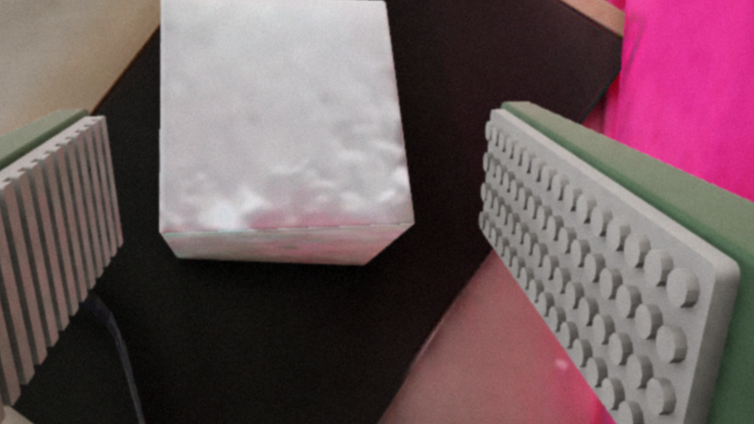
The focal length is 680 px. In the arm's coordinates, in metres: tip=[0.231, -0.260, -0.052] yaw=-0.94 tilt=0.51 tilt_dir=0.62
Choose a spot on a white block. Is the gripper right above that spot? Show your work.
White block: pixel (319, 98)
Going straight down, the gripper lands at: (301, 191)
Offset right in the picture ≈ 0.004 m
Offset up in the picture ≈ 0.019 m
Picture right, in the arm's axes = (cos(yaw), sin(yaw)) = (cos(-0.94), sin(-0.94)) = (0.590, -0.808)
Picture up, in the arm's axes = (-sin(yaw), cos(yaw)) = (0.808, 0.590)
Move = offset right * picture right + offset up * picture up = 0.004 * (0.590, -0.808) + 0.019 * (0.808, 0.590) = (0.018, 0.008) m
New position = tip + move = (0.231, -0.260) + (0.018, 0.008) = (0.249, -0.252) m
Distance to move = sqrt(0.018^2 + 0.008^2) = 0.01970 m
Lined up (within 0.02 m)? 0.01970 < 0.02, so yes
